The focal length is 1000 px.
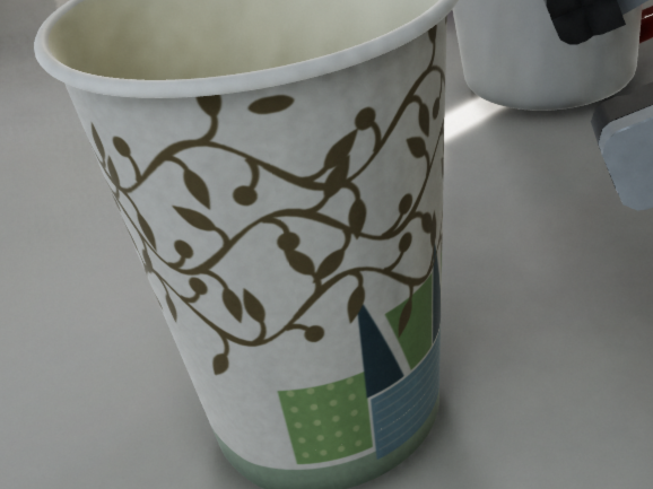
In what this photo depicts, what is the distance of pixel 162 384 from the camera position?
0.28 meters

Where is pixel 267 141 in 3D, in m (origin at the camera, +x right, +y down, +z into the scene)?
(-0.011, -0.018, 0.179)

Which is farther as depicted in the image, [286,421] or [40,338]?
[40,338]

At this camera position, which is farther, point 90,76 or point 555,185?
point 555,185

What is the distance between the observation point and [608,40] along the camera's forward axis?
37.2 centimetres

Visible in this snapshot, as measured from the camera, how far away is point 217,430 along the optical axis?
0.24m

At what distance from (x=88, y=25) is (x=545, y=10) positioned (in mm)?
196

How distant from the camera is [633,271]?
29.4cm

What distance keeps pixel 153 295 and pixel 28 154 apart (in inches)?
5.41

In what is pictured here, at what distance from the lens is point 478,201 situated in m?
0.34

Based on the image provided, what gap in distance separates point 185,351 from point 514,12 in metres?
0.20

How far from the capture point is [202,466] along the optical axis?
9.96 inches

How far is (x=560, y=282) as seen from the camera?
29.4 centimetres

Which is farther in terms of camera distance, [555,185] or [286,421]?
[555,185]

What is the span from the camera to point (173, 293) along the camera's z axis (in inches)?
8.29

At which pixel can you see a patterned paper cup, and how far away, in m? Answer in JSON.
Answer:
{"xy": [332, 237], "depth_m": 0.195}

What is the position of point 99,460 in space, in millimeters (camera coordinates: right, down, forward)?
(-57, 55, 261)

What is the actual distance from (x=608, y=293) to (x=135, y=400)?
5.39 inches
